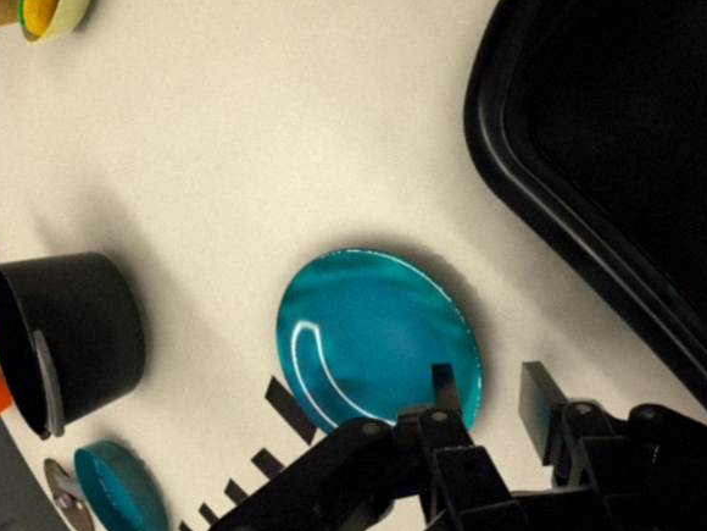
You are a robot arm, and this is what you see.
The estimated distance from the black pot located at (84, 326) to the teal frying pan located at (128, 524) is 0.26 m.
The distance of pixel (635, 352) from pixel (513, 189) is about 0.08 m.
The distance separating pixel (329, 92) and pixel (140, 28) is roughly 0.16 m.
